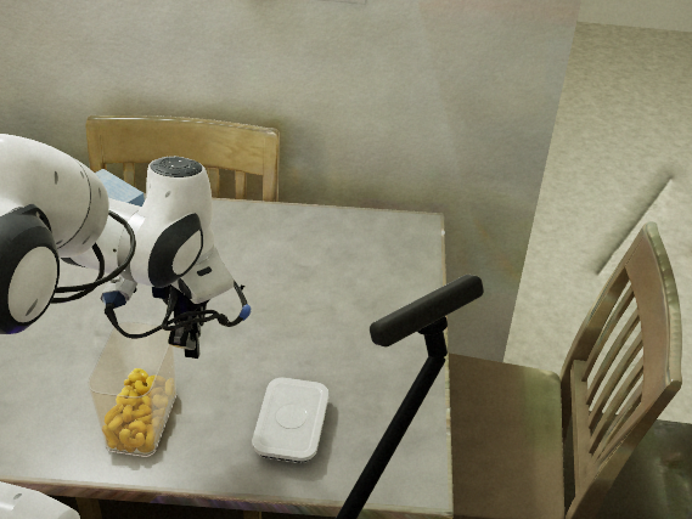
the chair at <525, 494> camera range: 1.83 meters
the clear container at <141, 418> camera range: 1.43 meters
the white lid at <294, 439> camera range: 1.50 meters
pixel <331, 474> camera range: 1.48 meters
pixel <139, 305> camera range: 1.76 meters
pixel <123, 212> camera range: 1.18 meters
more remote of pixel <3, 139> and pixel <175, 153>: pixel <175, 153>
further back: pixel <353, 366> or pixel <454, 378>: pixel <454, 378>
